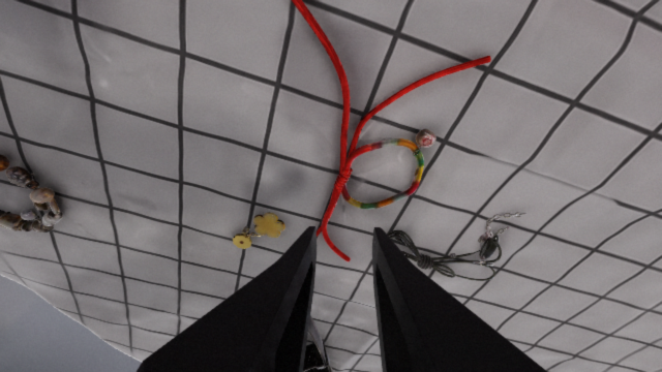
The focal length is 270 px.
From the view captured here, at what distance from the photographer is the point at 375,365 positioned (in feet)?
0.945

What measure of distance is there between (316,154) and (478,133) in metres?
0.088

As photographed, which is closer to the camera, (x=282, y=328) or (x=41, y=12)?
(x=282, y=328)

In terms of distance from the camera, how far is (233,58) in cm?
12.8

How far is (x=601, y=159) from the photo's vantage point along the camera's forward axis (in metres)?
0.143

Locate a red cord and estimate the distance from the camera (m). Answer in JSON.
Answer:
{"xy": [303, 11], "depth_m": 0.112}

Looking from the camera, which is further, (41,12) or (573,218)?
(573,218)

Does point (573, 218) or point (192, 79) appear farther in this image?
point (573, 218)

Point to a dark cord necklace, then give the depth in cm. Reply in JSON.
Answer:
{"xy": [422, 262], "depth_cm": 18.5}

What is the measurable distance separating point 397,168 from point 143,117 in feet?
0.473

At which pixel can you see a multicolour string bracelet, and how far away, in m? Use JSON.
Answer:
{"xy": [421, 138], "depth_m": 0.140}

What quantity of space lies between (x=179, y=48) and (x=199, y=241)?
129 mm

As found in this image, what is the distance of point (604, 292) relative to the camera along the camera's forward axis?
0.684 ft

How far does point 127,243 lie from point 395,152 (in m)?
0.206

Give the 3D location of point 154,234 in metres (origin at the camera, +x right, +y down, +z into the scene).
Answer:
(-0.128, 0.035, 0.194)

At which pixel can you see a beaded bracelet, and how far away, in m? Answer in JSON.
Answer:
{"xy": [54, 216], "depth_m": 0.179}

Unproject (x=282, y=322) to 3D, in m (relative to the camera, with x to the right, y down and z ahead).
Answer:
(-0.012, 0.033, 0.064)

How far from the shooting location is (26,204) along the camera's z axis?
0.597ft

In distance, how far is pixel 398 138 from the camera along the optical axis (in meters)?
0.143

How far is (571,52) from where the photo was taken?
0.116 m

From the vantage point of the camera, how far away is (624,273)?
19.6cm
